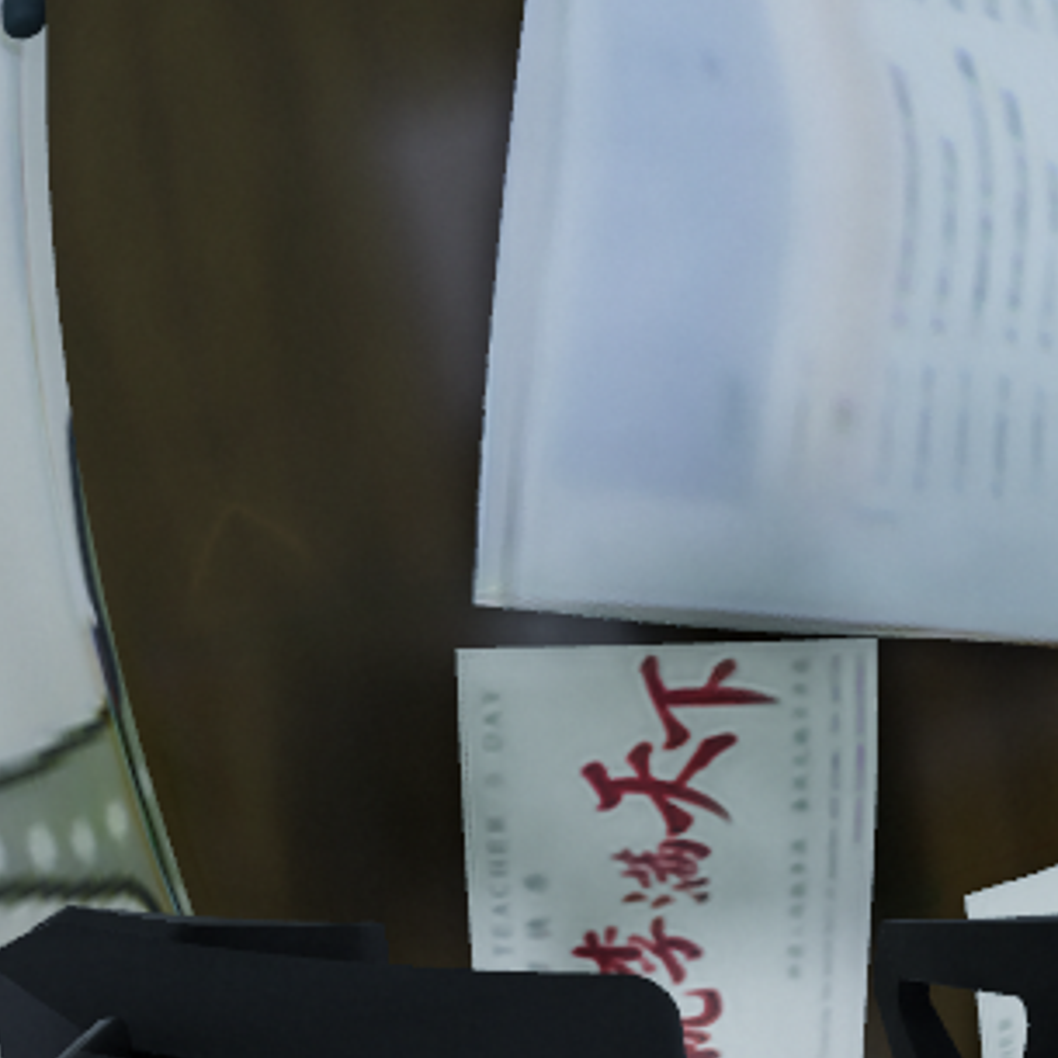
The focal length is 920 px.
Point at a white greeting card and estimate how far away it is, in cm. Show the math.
Position in the image: (751, 754)
Edges: (468, 873), (873, 862)
Span in pixels = √((873 - 468)² + (873 - 862)²) = 405 px
Real span ≈ 9.0 cm
Depth = focal length × real span / span in pixels = 920 × 9.0 / 405 = 20.4 cm
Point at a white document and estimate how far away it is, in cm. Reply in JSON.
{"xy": [955, 386], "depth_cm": 19.2}
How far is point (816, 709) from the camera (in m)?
0.194
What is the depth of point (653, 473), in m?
0.188
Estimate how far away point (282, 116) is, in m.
0.191
